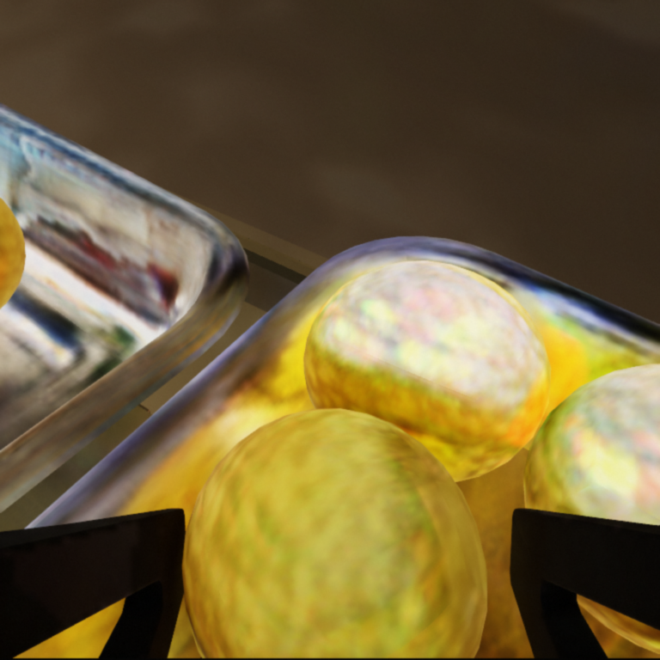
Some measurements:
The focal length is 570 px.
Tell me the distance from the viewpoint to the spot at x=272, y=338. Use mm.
140 millimeters.
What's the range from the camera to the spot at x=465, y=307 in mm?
119 millimeters.
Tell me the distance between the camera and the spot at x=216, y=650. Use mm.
86 millimeters.
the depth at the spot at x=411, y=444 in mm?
101 millimeters.
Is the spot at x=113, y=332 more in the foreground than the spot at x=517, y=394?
No.
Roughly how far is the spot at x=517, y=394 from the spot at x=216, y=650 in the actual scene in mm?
73 millimeters.
